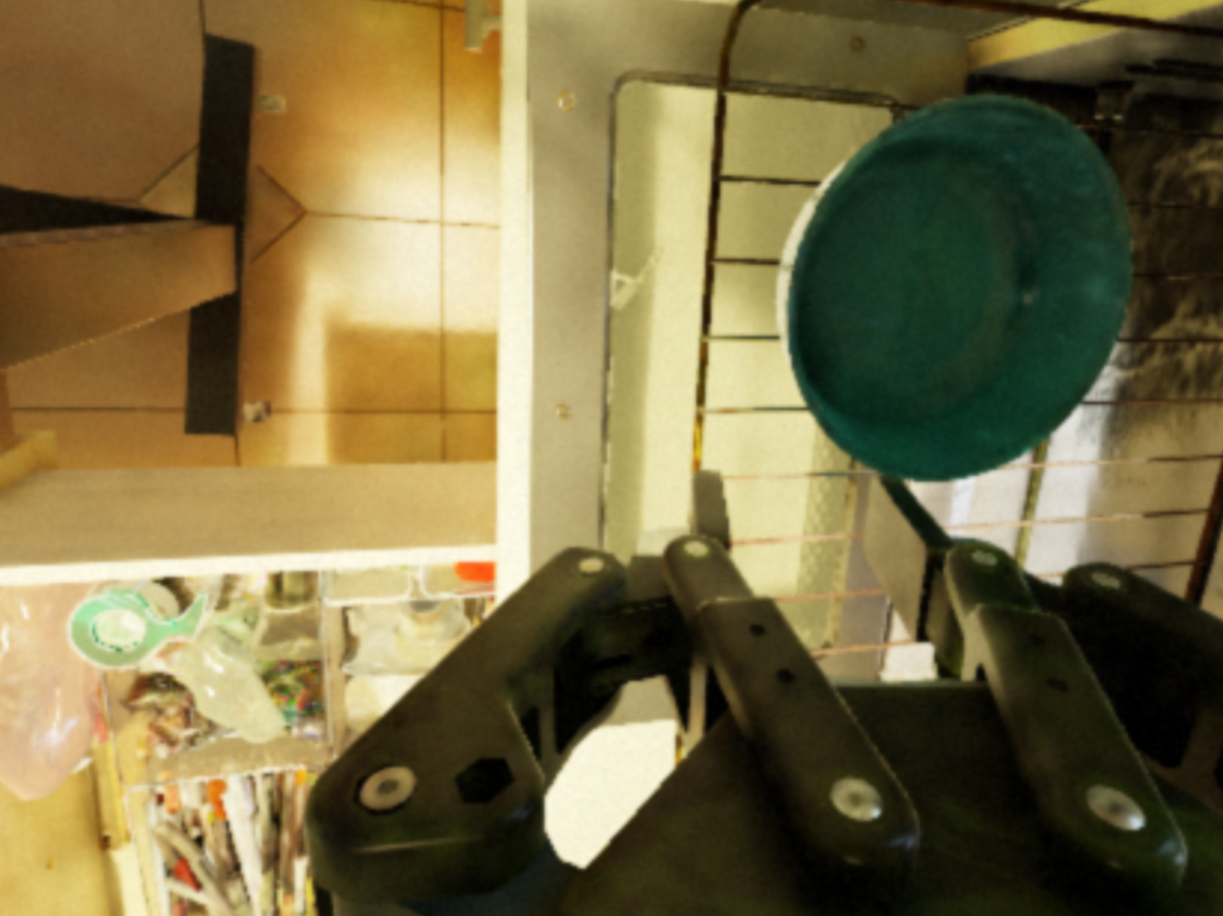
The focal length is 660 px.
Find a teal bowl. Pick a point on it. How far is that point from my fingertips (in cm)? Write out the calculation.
Where the fingertips would meet: pixel (791, 509), depth ≈ 16.7 cm
Teal bowl: pixel (941, 295), depth ≈ 23.8 cm
Forward = object depth - fingertip depth = 23.8 - 16.7 = 7.1 cm
Right of the fingertips ≈ 6.7 cm
Down from the fingertips ≈ -6.1 cm
Straight-line distance = √(forward² + right² + down²) = √(7.1² + 6.7² + (-6.1)²) = 11.5 cm
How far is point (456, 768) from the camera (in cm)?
7.1
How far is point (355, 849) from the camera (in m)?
0.063
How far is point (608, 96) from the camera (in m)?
0.268
